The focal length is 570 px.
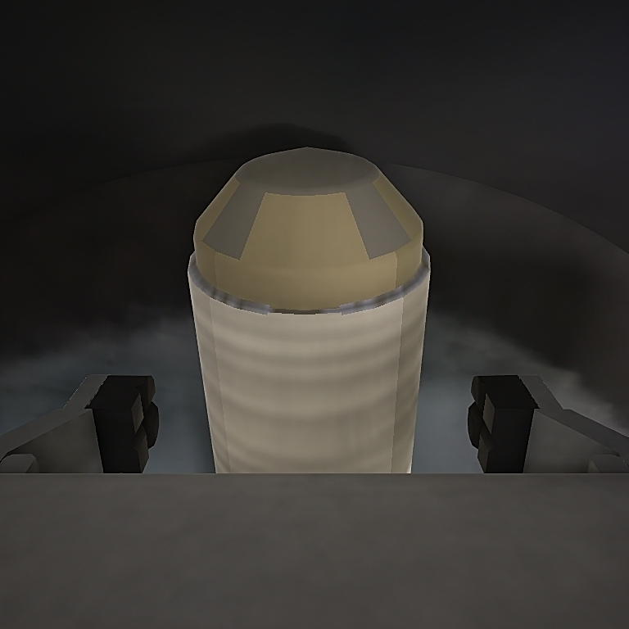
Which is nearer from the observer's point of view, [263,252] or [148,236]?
[263,252]

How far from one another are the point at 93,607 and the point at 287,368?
0.049 m

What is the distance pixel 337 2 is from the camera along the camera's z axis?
9.2 centimetres

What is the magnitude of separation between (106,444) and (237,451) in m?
0.029

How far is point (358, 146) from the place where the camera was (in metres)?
0.127

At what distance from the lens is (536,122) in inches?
4.49

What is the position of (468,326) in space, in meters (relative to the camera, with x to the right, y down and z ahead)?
(0.041, 0.003, 0.152)

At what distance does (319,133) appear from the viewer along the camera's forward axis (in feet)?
0.405

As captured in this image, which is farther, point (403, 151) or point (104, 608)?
point (403, 151)

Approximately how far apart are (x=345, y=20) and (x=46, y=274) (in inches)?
3.74

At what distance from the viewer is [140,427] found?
0.131 metres

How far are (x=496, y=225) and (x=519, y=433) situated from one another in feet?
0.163

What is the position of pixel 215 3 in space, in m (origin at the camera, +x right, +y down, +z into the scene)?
(-0.016, -0.050, 0.092)

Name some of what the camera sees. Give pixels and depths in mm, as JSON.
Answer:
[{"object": "bamboo wok brush", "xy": [287, 300], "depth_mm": 99}]

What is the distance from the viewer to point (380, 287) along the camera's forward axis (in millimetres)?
102

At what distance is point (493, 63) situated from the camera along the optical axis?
0.334ft

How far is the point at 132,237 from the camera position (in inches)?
5.47

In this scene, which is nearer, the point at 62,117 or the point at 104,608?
the point at 104,608
